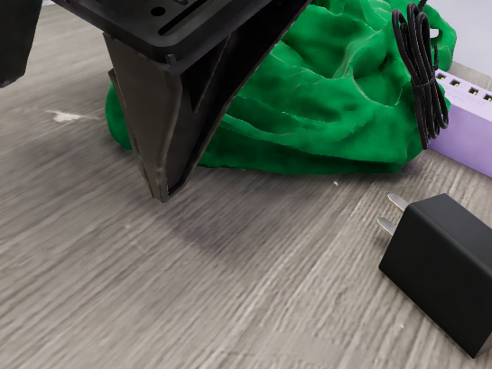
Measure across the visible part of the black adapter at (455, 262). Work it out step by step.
Actual size ≈ 4.2 cm
Edge pixels: (429, 318), (477, 217)
Size in pixels = √((477 − 429)² + (318 − 217)²) = 112 px
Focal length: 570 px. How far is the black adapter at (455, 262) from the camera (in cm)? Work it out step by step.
Distance = focal length × actual size ÷ size in pixels = 570 × 4.2 ÷ 112 = 21.4 cm
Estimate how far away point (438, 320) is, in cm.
20.9
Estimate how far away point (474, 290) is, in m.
0.195
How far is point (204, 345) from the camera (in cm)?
17.6
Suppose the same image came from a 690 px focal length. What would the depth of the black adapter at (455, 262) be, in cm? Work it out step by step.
Distance = focal length × actual size ÷ size in pixels = 690 × 4.2 ÷ 112 = 25.9 cm
